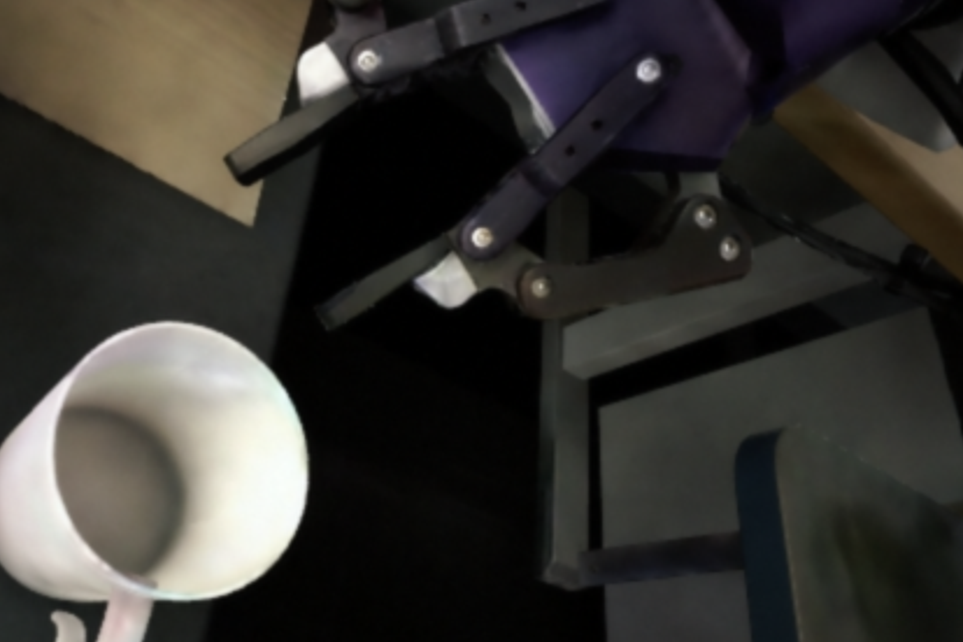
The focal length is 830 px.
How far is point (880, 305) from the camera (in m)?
1.82
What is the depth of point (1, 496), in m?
0.24
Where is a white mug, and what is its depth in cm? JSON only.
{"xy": [224, 484], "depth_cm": 27.2}
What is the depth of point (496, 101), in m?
1.47
